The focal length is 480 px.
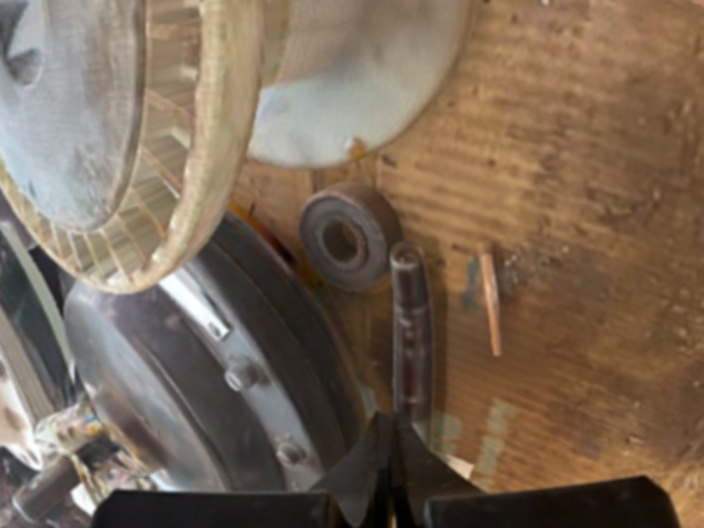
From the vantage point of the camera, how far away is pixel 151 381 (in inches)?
6.09

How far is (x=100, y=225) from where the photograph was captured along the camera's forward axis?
0.288 feet

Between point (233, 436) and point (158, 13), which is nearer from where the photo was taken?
point (158, 13)

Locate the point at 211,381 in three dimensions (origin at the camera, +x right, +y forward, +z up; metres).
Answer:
(-0.046, 0.150, -0.038)

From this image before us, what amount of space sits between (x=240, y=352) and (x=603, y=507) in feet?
0.411

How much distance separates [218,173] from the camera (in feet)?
0.213

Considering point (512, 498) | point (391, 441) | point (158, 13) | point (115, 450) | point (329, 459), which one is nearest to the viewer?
point (512, 498)

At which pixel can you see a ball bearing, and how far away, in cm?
(345, 258), 16.4 cm

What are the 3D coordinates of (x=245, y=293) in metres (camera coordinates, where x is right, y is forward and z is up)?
(-0.033, 0.146, -0.008)

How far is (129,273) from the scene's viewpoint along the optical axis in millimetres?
91

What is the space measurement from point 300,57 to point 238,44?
0.232 feet

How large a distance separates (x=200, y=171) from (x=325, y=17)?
7.2cm

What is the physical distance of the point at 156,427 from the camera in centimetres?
16.6

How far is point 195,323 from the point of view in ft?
0.497

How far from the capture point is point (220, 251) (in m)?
0.151

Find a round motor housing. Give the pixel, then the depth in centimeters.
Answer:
[2, 338], 16.6 centimeters

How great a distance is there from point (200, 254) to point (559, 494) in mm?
133

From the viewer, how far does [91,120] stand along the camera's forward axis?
7.3 centimetres

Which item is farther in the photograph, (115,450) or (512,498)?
(115,450)
